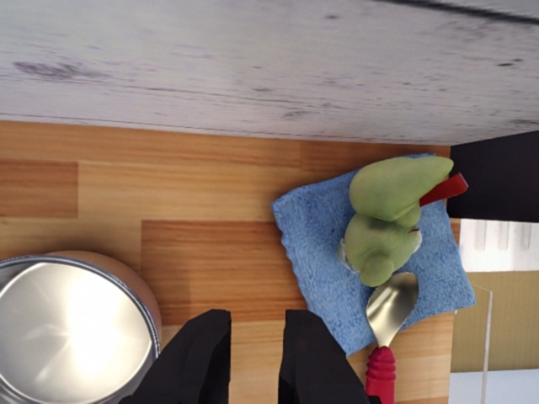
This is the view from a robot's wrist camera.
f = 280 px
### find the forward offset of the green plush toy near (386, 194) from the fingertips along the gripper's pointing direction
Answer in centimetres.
about 3.2 centimetres

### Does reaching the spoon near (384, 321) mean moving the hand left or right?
right

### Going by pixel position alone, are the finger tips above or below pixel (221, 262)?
below

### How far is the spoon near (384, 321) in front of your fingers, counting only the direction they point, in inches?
about 2.6 inches

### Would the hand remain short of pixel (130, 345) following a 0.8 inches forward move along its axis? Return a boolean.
true

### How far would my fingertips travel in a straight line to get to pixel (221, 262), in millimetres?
about 69 millimetres

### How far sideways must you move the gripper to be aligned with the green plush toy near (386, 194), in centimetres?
right 5.3 centimetres

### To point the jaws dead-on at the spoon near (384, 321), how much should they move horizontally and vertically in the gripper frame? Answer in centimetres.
right 7.3 centimetres / down 4.2 centimetres

